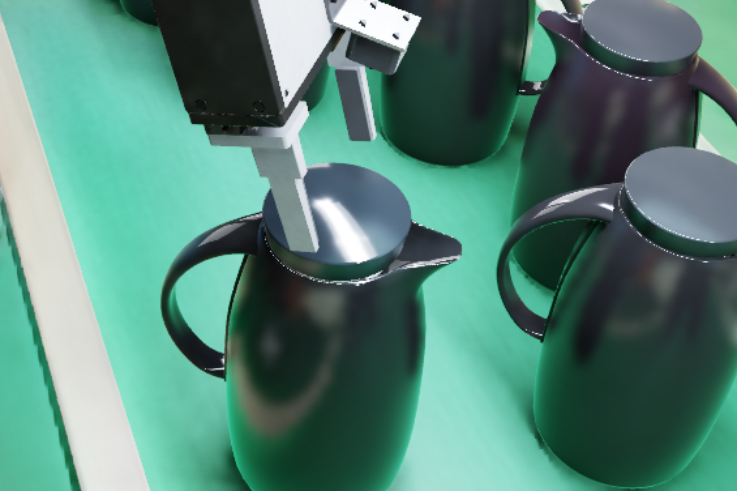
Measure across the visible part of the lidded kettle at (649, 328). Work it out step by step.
Real size ≈ 15.4 cm
Edge pixels: (502, 244), (735, 377)
Size in the image = sqrt((735 - 502)^2 + (377 - 244)^2) = 268 px
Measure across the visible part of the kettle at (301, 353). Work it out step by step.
Real size ≈ 15.2 cm
Edge pixels: (176, 347), (423, 359)
Size in the image = sqrt((423 - 176)^2 + (359 - 347)^2) = 247 px
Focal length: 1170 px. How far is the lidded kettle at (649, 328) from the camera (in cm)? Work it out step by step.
Distance = focal length * real size / size in the image = 1170 * 15.4 / 268 = 67.2 cm
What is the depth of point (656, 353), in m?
0.653
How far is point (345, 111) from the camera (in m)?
0.614
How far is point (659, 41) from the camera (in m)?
0.744
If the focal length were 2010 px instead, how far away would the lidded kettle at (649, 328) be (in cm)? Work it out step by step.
Distance = focal length * real size / size in the image = 2010 * 15.4 / 268 = 115.5 cm
